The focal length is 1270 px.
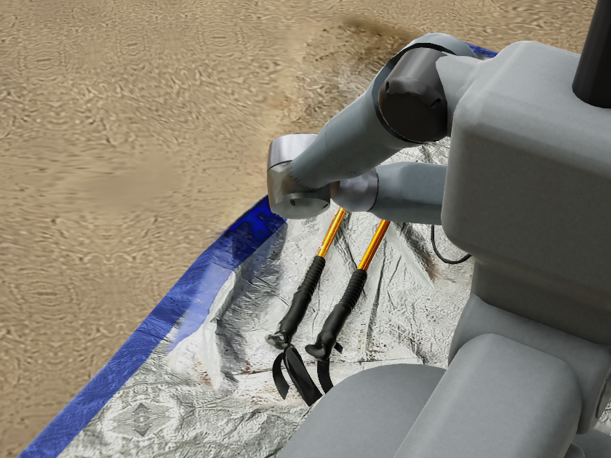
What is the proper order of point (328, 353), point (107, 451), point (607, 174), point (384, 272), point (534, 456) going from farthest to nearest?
point (384, 272), point (328, 353), point (107, 451), point (534, 456), point (607, 174)

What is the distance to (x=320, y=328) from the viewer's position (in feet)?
7.404

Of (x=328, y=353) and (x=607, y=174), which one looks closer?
(x=607, y=174)

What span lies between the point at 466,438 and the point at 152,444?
723 millimetres

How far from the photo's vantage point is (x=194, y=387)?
2.138 meters

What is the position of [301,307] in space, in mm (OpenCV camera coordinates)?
(-7, 139, 2261)

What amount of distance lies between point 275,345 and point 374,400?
0.447m

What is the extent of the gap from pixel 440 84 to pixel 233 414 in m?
0.811

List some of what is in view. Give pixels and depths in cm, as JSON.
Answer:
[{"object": "orange hiking pole", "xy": [292, 318], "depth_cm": 223.4}]

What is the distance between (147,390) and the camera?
212.8 centimetres

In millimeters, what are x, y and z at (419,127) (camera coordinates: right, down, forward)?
(137, -122, 1530)

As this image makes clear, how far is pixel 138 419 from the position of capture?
2.077 m

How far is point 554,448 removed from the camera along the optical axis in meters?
1.482

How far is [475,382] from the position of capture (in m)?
1.523

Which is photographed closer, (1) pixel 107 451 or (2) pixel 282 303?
(1) pixel 107 451

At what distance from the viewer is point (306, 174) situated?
1748 mm

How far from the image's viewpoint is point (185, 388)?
7.003ft

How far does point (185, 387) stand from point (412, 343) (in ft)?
1.332
